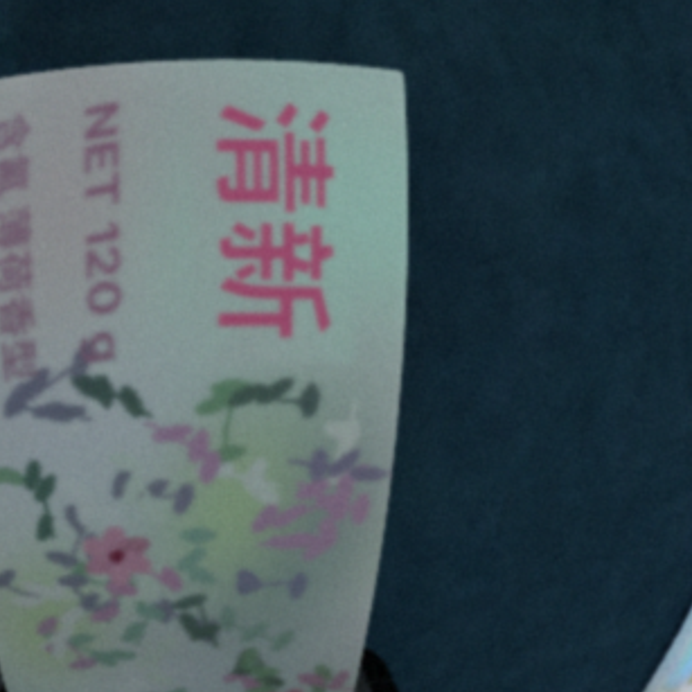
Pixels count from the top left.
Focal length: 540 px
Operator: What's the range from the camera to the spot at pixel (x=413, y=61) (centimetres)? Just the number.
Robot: 16.0
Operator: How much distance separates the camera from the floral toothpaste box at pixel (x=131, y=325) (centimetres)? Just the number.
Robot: 6.1
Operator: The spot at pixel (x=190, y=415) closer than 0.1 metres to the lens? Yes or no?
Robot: yes
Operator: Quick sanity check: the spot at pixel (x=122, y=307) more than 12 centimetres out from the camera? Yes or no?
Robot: no
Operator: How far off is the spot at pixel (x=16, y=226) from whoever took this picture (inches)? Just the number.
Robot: 2.2
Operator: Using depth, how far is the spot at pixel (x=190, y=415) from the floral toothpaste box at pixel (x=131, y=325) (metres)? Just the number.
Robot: 0.014
